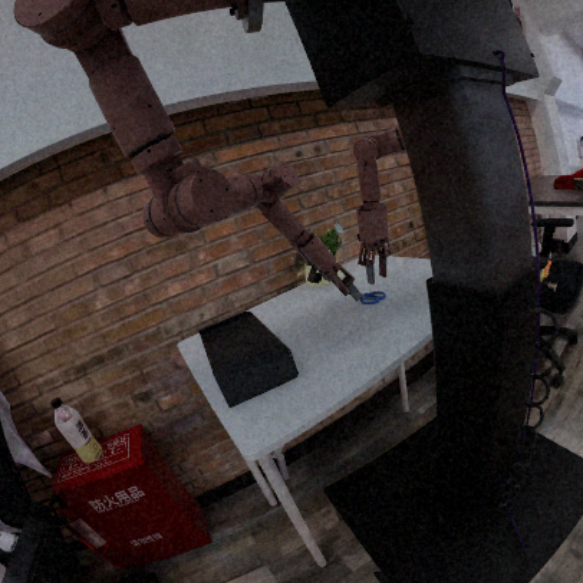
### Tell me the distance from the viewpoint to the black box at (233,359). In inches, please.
22.9 inches

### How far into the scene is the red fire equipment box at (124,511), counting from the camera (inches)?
30.2 inches

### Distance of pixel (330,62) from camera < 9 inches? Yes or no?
no

